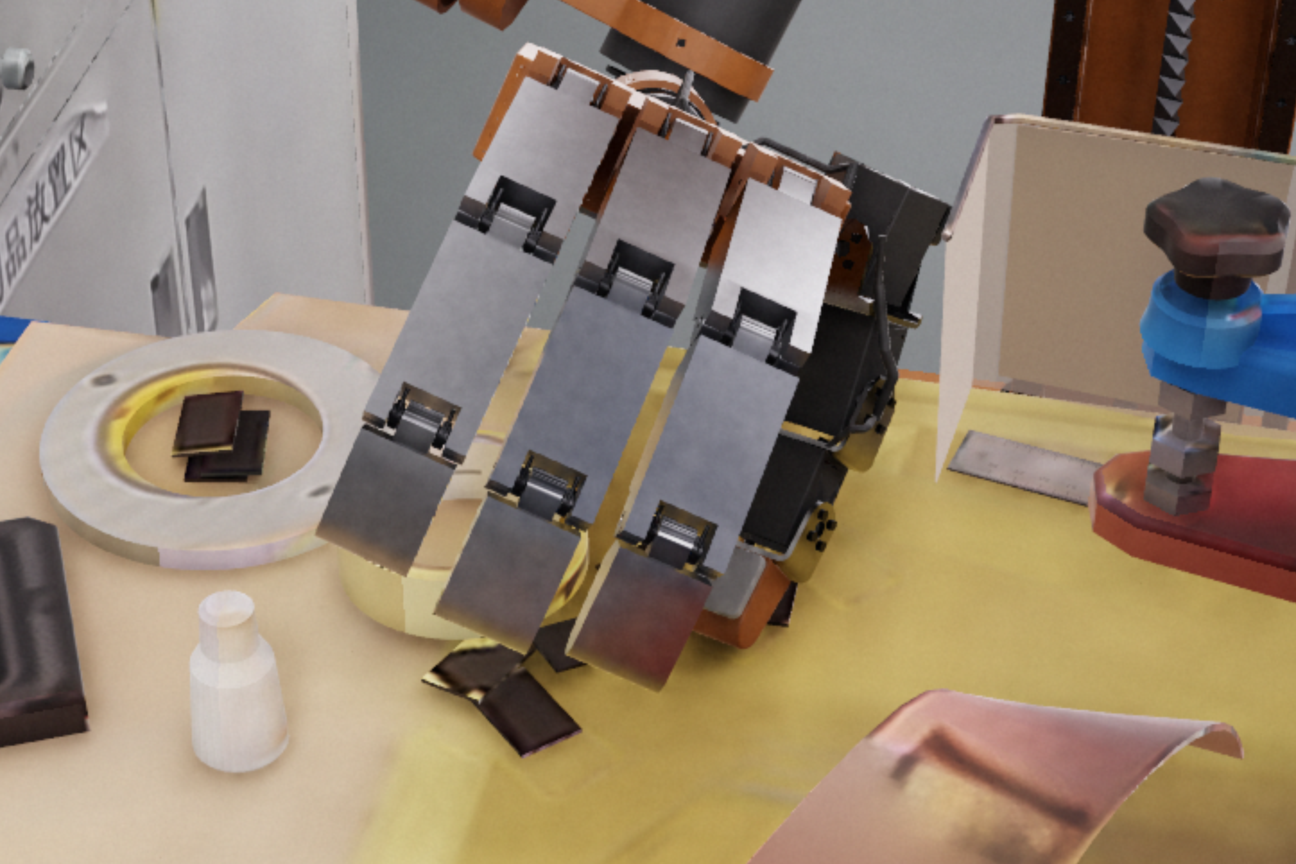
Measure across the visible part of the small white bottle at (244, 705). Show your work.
Actual span ≈ 3.0 cm
Edge pixels: (192, 711), (282, 701)
Span in pixels = √((282 − 192)² + (711 − 701)²) = 91 px
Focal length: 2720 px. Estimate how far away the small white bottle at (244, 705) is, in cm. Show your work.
Distance = focal length × actual span / span in pixels = 2720 × 3.0 / 91 = 89.7 cm
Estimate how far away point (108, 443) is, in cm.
102.2
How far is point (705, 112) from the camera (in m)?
1.013
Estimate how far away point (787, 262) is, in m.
0.801
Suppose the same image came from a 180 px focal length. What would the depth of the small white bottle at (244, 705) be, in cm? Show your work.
Distance = focal length × actual span / span in pixels = 180 × 3.0 / 91 = 5.9 cm
